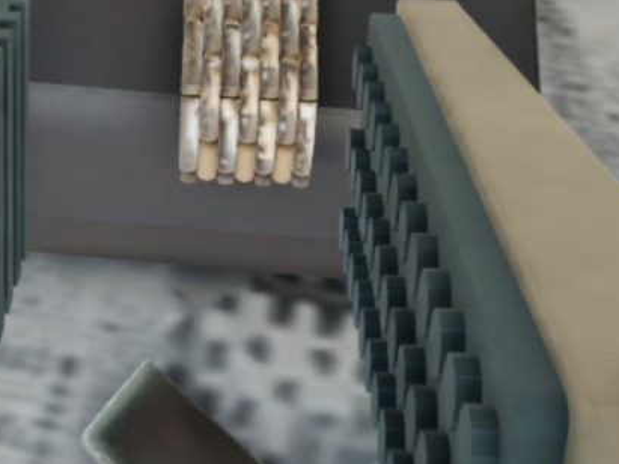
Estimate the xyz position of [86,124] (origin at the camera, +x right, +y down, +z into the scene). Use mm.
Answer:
(-21, -10, 136)

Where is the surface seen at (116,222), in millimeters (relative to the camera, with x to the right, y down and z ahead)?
(-21, -1, 156)

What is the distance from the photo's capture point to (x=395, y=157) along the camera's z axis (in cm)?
8.0

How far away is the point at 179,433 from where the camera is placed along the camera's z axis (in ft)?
0.488

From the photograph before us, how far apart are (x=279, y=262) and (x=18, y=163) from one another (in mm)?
66

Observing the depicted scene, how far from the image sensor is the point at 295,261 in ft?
0.527

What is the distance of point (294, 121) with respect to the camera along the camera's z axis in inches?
5.16

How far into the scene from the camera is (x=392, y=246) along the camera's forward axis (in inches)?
3.31

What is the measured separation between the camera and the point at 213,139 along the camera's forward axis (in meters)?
0.132

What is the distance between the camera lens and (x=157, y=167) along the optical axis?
0.466 ft

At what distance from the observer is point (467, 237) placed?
65mm

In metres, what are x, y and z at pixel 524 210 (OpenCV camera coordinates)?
(0.010, -0.001, 0.066)

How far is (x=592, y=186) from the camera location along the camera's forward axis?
7.0 centimetres
